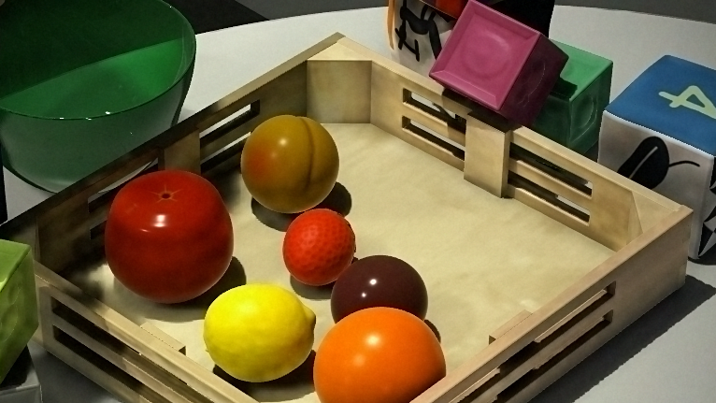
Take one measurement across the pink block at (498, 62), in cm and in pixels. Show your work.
True size: about 7.4 cm
Edges: (448, 37), (551, 90)
Size in pixels = sqrt((551 - 448)^2 + (90 - 37)^2) = 116 px
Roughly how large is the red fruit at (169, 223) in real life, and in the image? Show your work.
True size: about 7.7 cm
Edges: (169, 170), (169, 302)
Size in pixels = 302 - 170 = 132 px
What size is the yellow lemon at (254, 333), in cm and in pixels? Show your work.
True size: about 6.1 cm
Edges: (202, 333), (314, 333)
Size in pixels = 314 - 202 = 112 px
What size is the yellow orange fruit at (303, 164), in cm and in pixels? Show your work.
True size: about 5.9 cm
Edges: (241, 164), (339, 164)
Size in pixels = 339 - 241 = 98 px
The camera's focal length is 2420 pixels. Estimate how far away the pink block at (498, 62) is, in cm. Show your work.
Distance = focal length * true size / size in pixels = 2420 * 7.4 / 116 = 154.4 cm
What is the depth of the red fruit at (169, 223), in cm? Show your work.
Distance = focal length * true size / size in pixels = 2420 * 7.7 / 132 = 141.2 cm
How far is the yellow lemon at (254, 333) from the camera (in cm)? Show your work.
Distance = focal length * true size / size in pixels = 2420 * 6.1 / 112 = 131.8 cm
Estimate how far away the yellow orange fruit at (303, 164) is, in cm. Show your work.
Distance = focal length * true size / size in pixels = 2420 * 5.9 / 98 = 145.7 cm
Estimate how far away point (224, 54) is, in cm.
162.3
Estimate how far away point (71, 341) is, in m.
1.362
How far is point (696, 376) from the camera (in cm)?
136.0
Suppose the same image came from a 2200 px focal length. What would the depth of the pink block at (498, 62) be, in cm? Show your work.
Distance = focal length * true size / size in pixels = 2200 * 7.4 / 116 = 140.3 cm
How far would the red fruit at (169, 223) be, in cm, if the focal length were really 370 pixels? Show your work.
Distance = focal length * true size / size in pixels = 370 * 7.7 / 132 = 21.6 cm
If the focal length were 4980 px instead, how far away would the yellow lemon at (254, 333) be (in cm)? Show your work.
Distance = focal length * true size / size in pixels = 4980 * 6.1 / 112 = 271.2 cm
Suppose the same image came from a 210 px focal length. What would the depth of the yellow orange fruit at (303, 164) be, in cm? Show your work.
Distance = focal length * true size / size in pixels = 210 * 5.9 / 98 = 12.6 cm
